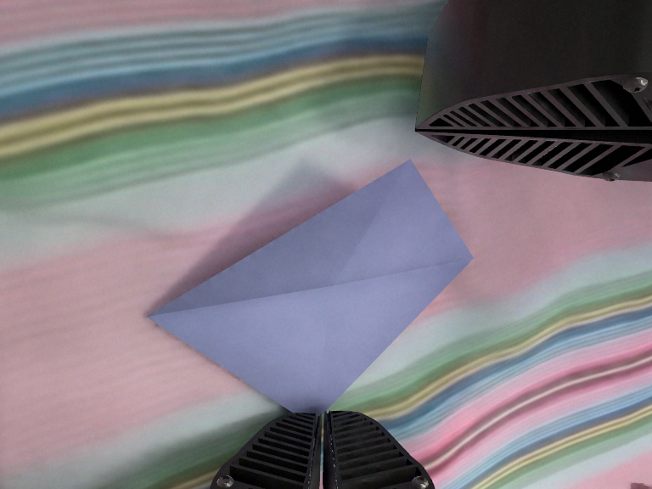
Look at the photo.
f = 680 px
Point (616,238) lies ahead of the gripper tips, along the gripper axis, by 5.1 cm.
Measured from the fingertips in the gripper frame, point (637,472) lies 15.2 cm to the right, 8.1 cm down and 10.8 cm forward.
Aligning the claw with point (616,238) in the end effector's frame takes 10.3 cm to the right and 5.0 cm up.
Using the gripper's own axes, the move from the fingertips to point (640,336) is 12.9 cm to the right, 0.2 cm up and 7.8 cm forward.
